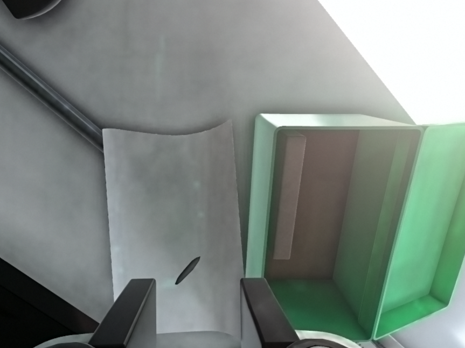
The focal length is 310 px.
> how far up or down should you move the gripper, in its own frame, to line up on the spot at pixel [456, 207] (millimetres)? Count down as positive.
-17
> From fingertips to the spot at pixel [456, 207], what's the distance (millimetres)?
217
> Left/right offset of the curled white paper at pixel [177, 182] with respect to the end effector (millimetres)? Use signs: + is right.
-19
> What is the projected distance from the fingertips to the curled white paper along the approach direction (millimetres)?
128
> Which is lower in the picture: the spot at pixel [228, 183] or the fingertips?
the fingertips
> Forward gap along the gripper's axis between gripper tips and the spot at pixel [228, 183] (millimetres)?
116
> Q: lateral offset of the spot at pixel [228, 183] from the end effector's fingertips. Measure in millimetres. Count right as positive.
16
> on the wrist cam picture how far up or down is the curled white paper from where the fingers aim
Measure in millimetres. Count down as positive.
-34
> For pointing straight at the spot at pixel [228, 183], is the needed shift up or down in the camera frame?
up
